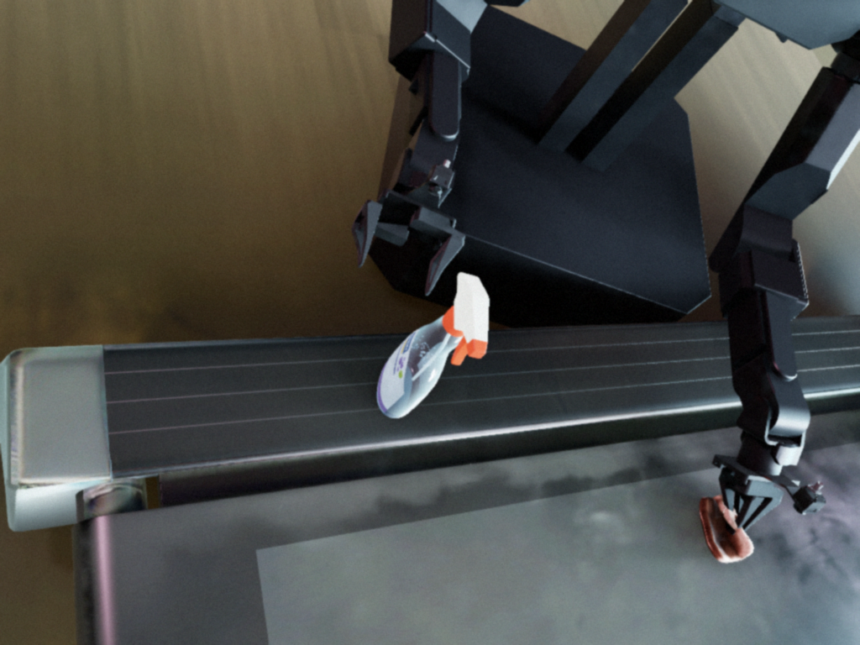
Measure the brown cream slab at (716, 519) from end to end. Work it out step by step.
Real size ≈ 9.4 cm
Opposite edges: (705, 497), (738, 560)
Apparent size = sqrt((738 - 705)^2 + (560 - 497)^2) = 71 px
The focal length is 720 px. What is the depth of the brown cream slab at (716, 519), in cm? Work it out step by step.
Depth = focal length * real size / apparent size = 720 * 9.4 / 71 = 95.3 cm
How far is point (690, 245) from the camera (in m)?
1.38
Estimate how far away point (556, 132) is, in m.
1.30
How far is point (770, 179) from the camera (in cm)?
109.7
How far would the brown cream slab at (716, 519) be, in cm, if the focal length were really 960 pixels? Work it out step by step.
Depth = focal length * real size / apparent size = 960 * 9.4 / 71 = 127.1 cm
